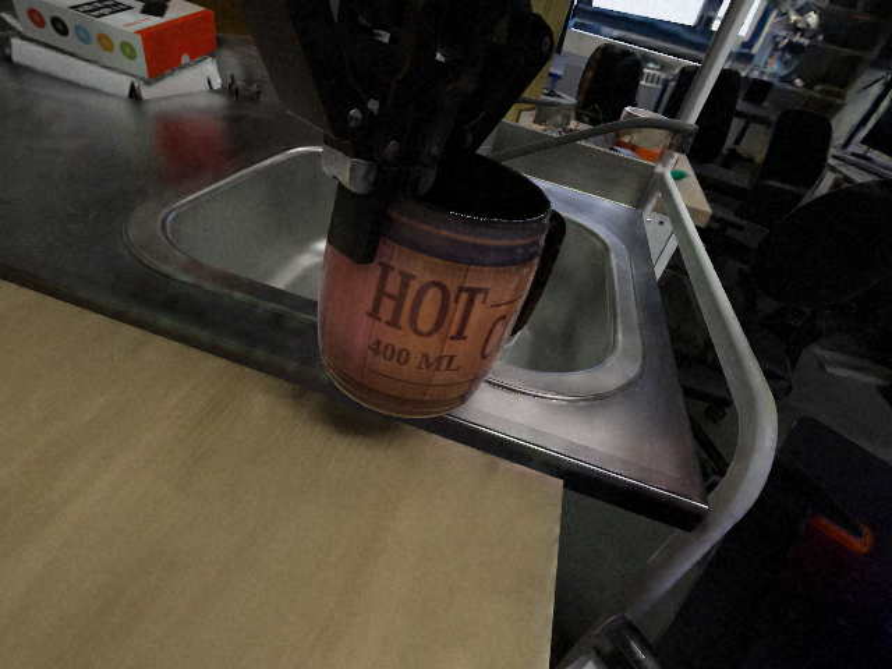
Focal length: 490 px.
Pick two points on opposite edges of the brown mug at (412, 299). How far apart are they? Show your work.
Physical size: about 13.2 cm
Endpoints: (344, 392), (511, 167)
Size in pixels = sqrt((511 - 344)^2 + (392 - 167)^2) = 280 px
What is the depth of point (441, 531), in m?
0.237
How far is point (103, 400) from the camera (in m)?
0.255
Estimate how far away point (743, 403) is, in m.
0.295
